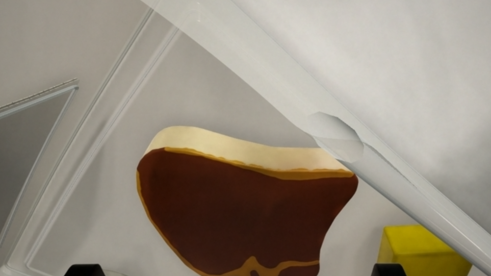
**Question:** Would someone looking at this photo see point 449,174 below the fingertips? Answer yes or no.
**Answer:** no

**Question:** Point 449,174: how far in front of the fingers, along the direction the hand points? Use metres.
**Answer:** 0.021

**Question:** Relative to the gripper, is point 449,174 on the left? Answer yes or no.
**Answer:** no

